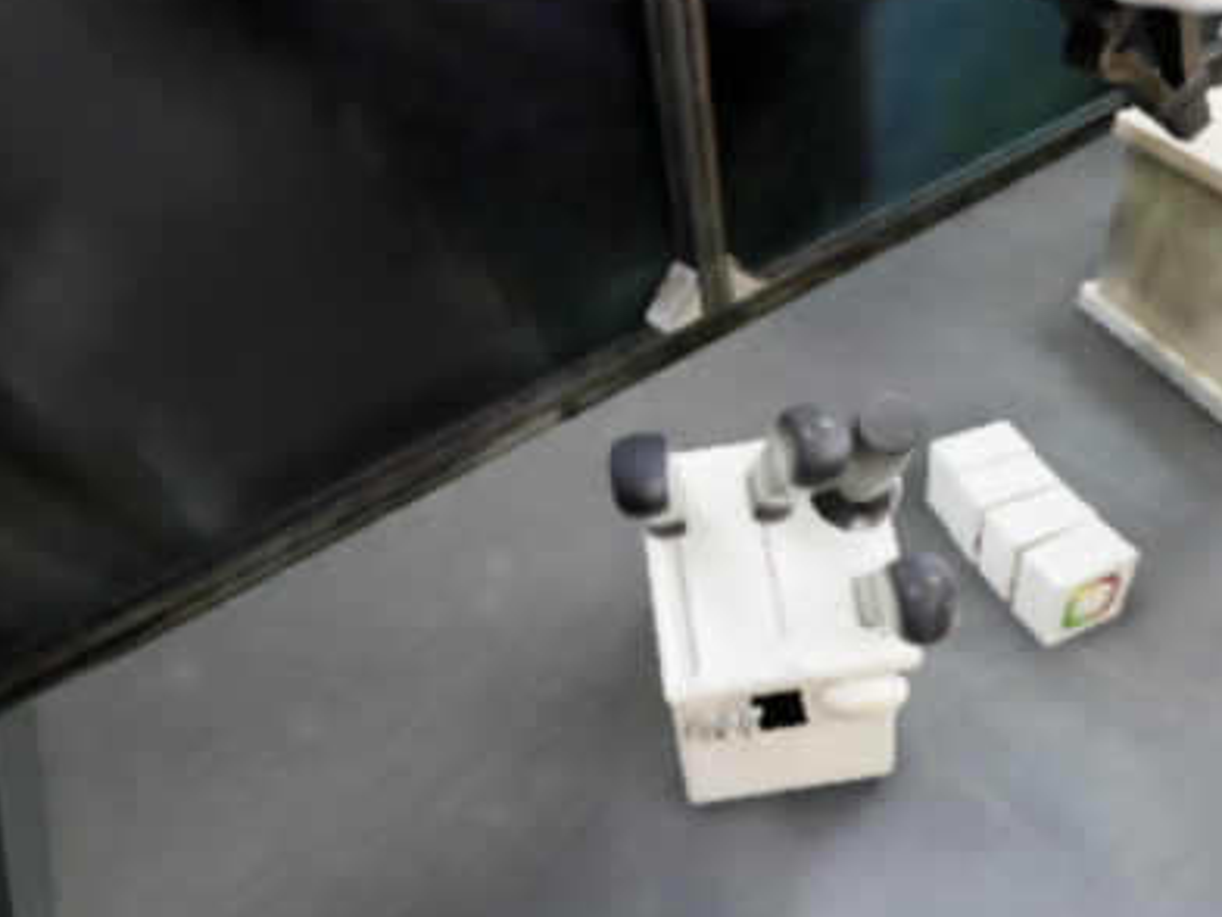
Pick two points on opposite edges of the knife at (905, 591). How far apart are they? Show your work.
Actual size ~ 1.8 cm
Edge pixels: (905, 555), (905, 642)
Size in pixels = 642 - 555 = 87 px
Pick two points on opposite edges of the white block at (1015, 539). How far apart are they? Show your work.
Actual size ~ 5.0 cm
Edge pixels: (982, 573), (1069, 486)
Size in pixels = sqrt((1069 - 982)**2 + (573 - 486)**2) = 123 px
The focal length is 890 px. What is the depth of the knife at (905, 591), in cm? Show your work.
Depth = focal length * actual size / size in pixels = 890 * 1.8 / 87 = 18.4 cm
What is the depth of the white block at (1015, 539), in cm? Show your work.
Depth = focal length * actual size / size in pixels = 890 * 5.0 / 123 = 36.2 cm
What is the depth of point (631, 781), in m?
0.326
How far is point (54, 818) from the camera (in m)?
0.341
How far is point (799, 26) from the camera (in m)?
0.488
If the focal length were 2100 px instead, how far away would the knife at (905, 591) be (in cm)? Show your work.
Depth = focal length * actual size / size in pixels = 2100 * 1.8 / 87 = 43.4 cm
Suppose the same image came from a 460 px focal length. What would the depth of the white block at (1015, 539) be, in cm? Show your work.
Depth = focal length * actual size / size in pixels = 460 * 5.0 / 123 = 18.7 cm
